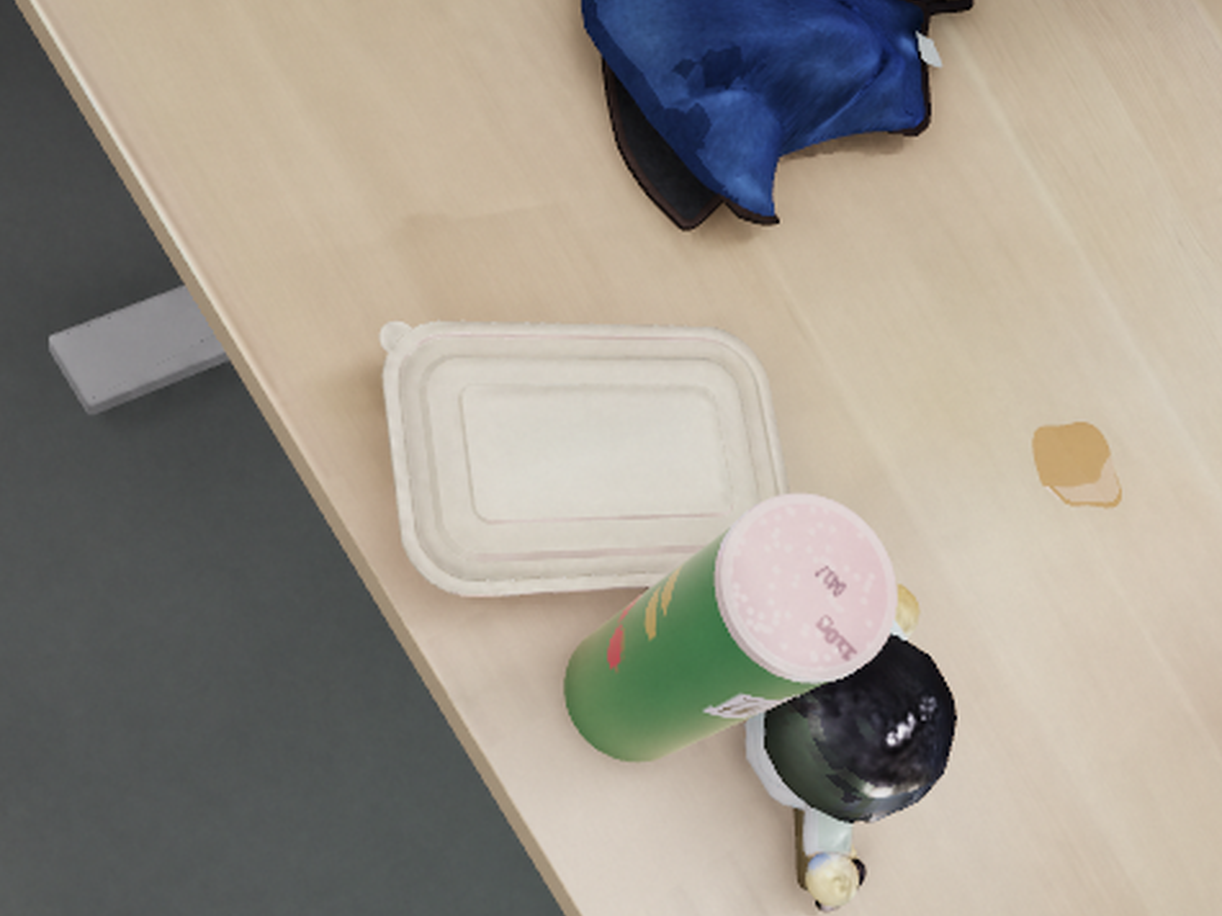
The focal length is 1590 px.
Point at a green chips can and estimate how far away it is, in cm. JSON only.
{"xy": [657, 662], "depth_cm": 62.2}
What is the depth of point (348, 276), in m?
0.735
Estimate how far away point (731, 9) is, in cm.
75.8
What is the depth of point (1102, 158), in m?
0.933
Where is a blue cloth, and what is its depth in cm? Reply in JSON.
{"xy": [731, 55], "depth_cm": 75.5}
